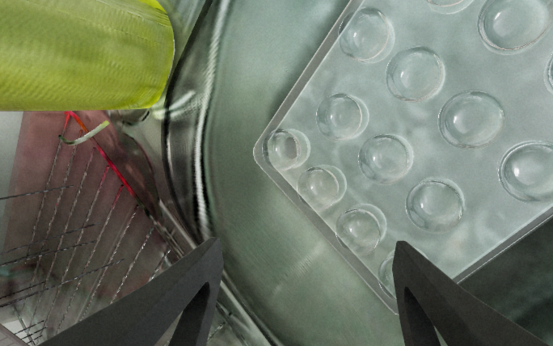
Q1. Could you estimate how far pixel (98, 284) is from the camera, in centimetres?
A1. 34.9 centimeters

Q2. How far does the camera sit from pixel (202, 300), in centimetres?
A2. 10.1 centimeters

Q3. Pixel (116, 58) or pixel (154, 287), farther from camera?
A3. Pixel (116, 58)

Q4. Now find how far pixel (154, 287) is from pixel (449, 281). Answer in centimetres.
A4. 7.2 centimeters

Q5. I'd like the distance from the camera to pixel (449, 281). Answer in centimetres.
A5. 7.4 centimeters

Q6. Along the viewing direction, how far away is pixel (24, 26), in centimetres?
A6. 17.1 centimeters

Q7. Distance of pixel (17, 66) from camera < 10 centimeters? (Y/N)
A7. N

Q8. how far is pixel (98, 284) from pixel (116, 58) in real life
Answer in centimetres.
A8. 24.8 centimeters

